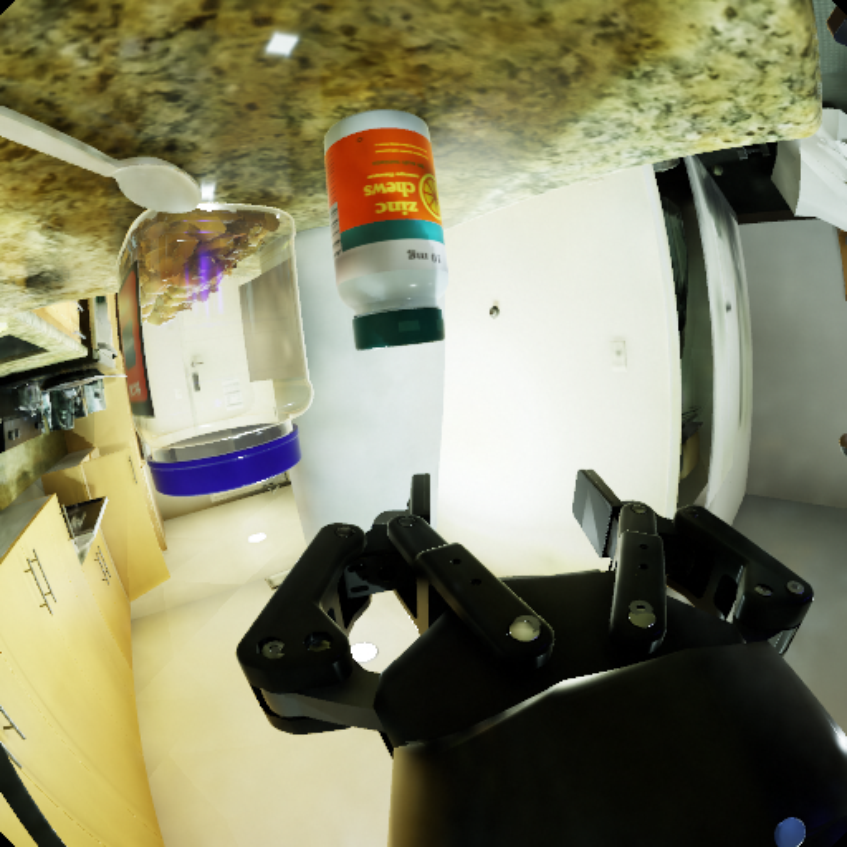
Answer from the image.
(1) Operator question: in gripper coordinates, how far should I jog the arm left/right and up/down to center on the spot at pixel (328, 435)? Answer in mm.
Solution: 112 millimetres left / 21 millimetres down
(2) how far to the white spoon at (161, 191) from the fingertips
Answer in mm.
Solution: 220 millimetres
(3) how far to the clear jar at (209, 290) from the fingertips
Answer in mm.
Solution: 183 millimetres
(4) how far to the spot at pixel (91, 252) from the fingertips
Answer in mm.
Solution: 306 millimetres
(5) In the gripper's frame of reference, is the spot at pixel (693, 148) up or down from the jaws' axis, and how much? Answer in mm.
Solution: 183 millimetres up
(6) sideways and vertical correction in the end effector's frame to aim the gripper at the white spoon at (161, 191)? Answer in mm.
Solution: 165 millimetres left / 144 millimetres up
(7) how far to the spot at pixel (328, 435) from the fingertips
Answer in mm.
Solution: 183 millimetres
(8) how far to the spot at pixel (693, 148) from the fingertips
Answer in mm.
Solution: 223 millimetres
